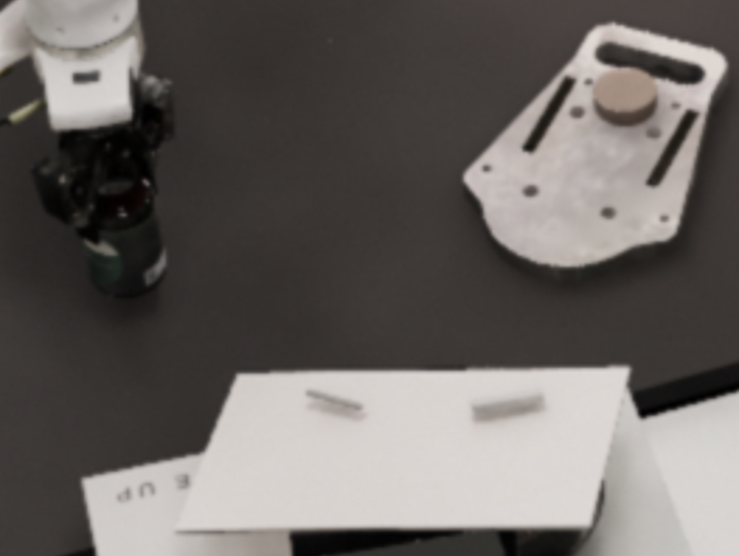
Query: If I'm looking through this camera, how far away is the white board near (276, 456)? [m] Just the number.
Result: 2.60
Query: Give me the range from the camera to the point at (203, 23). [m] Just the number.
Result: 3.17
Query: Estimate depth: the bottle near (127, 234). [m] Just the number.
Result: 2.85
Query: Depth of the point at (94, 360) from the viewer? [m] Just the number.
Result: 2.90
Query: Camera distance of the point at (692, 369)? [m] Just the number.
Result: 2.86
Query: In this picture, how far from the camera is the point at (99, 335)? [m] Just the number.
Result: 2.92
Query: If I'm looking through this camera, how far away is the point at (178, 548)? [m] Just the number.
Result: 2.65
Query: The point at (695, 158) — depth? [m] Just the number.
Result: 2.99
